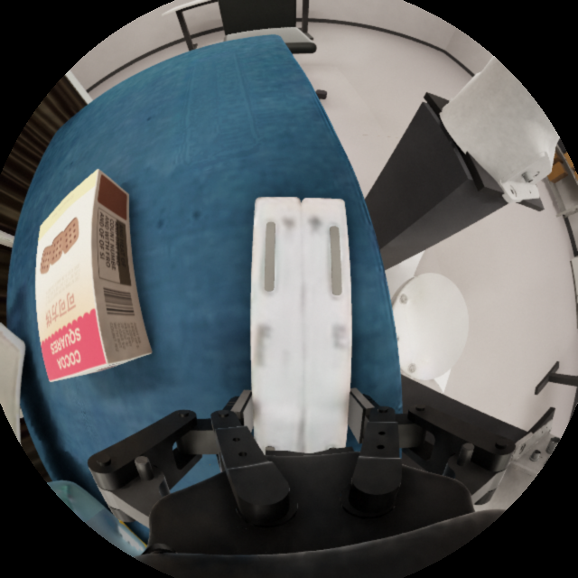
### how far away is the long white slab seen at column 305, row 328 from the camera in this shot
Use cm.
12.0 cm

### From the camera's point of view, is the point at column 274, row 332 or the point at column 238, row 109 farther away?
The point at column 238, row 109

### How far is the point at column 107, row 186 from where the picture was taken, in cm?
11.5 cm

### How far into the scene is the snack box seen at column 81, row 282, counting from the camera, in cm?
9.1 cm

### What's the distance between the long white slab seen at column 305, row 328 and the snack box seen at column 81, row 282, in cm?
14.7 cm

